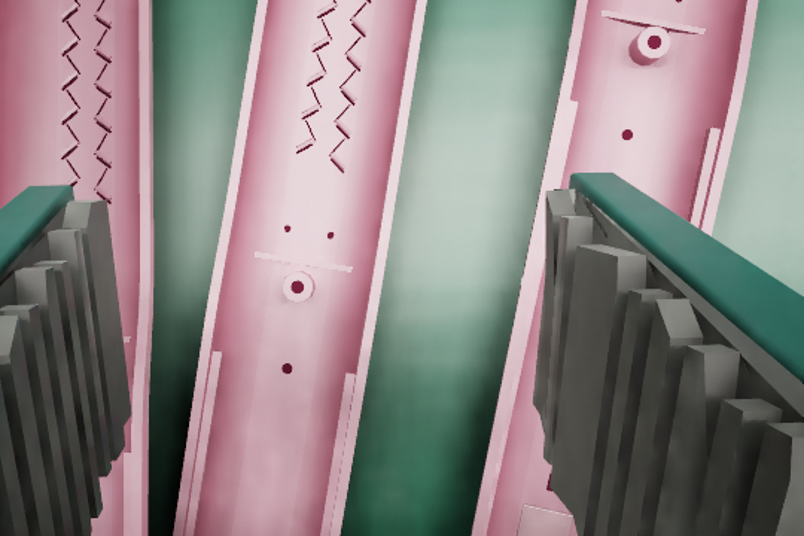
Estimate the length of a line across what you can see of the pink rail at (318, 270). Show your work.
Real size ≈ 2.9 cm
Endpoints: (216, 254), (382, 281)
Size in the image = sqrt((382 - 216)^2 + (281 - 254)^2) = 168 px
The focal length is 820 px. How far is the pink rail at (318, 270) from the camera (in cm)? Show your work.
Distance from the camera = focal length * real size / size in the image = 820 * 2.9 / 168 = 14.2 cm
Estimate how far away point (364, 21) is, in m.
0.148
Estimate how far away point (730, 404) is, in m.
0.042
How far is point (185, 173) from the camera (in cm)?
15.5
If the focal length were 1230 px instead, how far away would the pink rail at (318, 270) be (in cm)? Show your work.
Distance from the camera = focal length * real size / size in the image = 1230 * 2.9 / 168 = 21.2 cm
